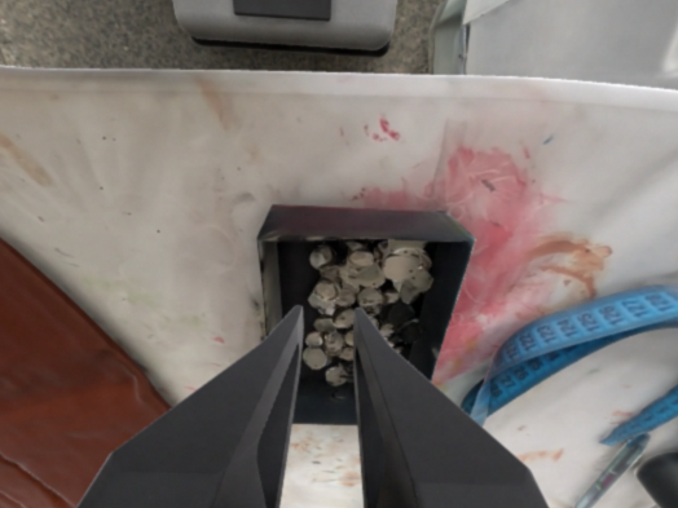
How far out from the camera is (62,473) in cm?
23.6

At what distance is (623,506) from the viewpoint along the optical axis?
0.943ft

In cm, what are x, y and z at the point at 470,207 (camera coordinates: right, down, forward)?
(6.1, -2.2, 13.3)

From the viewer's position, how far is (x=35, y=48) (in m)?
0.75

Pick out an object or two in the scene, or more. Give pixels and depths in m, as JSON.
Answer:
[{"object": "grey pen", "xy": [613, 468], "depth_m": 0.238}]

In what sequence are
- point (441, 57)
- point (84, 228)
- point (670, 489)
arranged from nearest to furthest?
point (84, 228) < point (670, 489) < point (441, 57)

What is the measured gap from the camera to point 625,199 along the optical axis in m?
0.13

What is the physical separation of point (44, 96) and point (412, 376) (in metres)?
0.17

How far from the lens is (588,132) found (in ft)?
0.39

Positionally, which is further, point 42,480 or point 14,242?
point 42,480

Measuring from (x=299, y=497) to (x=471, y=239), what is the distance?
1.014 feet

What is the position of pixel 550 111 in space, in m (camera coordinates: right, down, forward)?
(0.083, -0.056, 0.114)

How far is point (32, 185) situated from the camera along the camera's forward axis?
0.413 feet

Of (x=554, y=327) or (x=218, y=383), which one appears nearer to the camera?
(x=218, y=383)

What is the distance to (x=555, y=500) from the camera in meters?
0.28

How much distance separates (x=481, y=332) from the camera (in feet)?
0.57

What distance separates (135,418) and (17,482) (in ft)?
0.55

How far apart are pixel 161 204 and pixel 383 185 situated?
104mm
